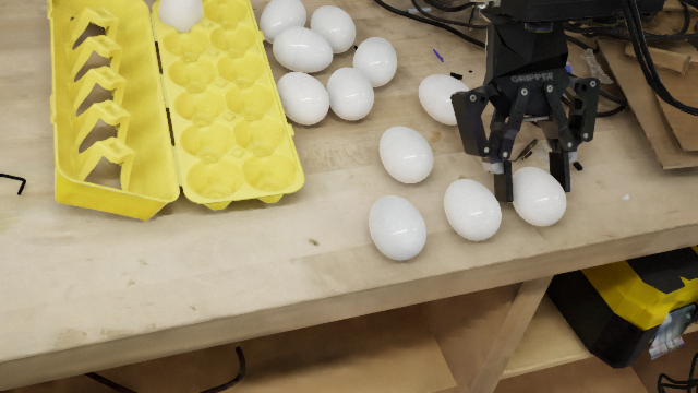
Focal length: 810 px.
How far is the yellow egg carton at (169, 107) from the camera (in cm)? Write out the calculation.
Physical span ≈ 20.3 cm
Edges: (50, 111), (281, 104)
Span in the image = sqrt((281 - 50)^2 + (111 - 104)^2) = 231 px
Distance = focal length * physical span / span in the image = 810 * 20.3 / 231 = 71.2 cm
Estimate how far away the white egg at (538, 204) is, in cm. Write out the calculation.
Physical span ≈ 5.3 cm
Edges: (538, 168), (538, 225)
Span in the image = 225 - 168 = 57 px
Distance = focal length * physical span / span in the image = 810 * 5.3 / 57 = 75.3 cm
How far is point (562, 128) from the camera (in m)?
0.738
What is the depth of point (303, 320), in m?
0.670
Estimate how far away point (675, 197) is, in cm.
80.2
